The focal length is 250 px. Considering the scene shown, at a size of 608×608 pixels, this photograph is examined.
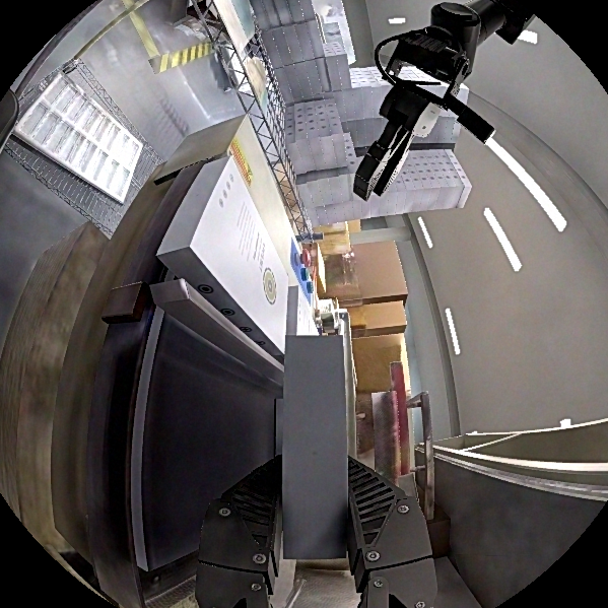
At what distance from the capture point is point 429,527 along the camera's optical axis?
0.51m

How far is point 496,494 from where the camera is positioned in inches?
12.10

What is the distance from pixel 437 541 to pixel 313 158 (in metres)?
1.24

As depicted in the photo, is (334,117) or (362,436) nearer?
(334,117)

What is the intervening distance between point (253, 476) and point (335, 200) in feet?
2.32

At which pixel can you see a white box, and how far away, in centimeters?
(320, 440), 9.9 centimeters

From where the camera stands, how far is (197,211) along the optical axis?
149 mm

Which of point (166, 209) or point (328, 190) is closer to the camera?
point (166, 209)

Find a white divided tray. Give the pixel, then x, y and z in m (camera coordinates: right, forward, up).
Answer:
(87, 154), at (-0.704, 0.489, 0.475)

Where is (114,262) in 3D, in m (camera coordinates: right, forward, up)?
(-0.192, 0.200, 0.041)

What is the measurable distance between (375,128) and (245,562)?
916 millimetres

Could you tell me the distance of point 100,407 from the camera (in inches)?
4.56

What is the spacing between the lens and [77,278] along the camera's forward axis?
29.9 cm

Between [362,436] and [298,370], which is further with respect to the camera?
[362,436]

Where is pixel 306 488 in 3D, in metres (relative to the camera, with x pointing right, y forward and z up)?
(0.001, 0.089, -0.081)

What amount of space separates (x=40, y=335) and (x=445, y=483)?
1.14m

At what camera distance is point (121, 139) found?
0.61 m

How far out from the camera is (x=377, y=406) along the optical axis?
80.5cm

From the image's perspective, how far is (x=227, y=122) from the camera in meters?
0.29
